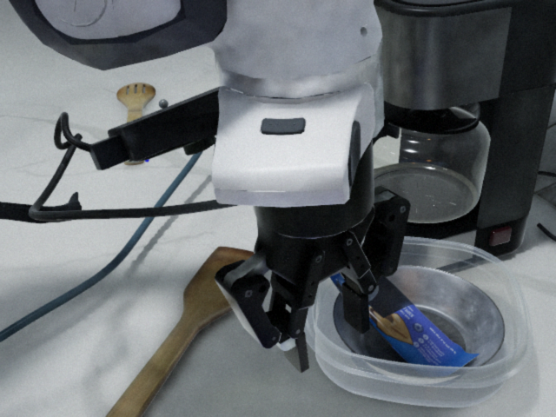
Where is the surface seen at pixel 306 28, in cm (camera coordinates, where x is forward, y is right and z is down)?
(29.2, 1.3, -8.2)

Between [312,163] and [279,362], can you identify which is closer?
[312,163]

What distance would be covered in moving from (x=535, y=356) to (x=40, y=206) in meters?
0.39

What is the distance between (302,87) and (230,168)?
0.05m

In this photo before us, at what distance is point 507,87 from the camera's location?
0.53m

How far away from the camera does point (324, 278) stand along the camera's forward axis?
415 millimetres

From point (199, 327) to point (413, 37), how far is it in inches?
11.44

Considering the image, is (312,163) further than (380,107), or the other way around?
(380,107)

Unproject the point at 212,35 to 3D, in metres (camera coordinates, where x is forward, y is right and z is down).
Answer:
(0.294, -0.030, -0.079)

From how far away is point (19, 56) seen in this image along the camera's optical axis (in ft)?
3.98

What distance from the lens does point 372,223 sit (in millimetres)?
448

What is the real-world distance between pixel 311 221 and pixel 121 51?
13.5cm

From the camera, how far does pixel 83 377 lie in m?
0.51

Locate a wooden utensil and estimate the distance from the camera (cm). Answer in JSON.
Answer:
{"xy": [133, 111], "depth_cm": 94.3}

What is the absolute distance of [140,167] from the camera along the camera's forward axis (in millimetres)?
811

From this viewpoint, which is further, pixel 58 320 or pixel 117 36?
pixel 58 320

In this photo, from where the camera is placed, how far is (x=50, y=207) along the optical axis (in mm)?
423

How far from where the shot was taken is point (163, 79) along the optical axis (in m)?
1.08
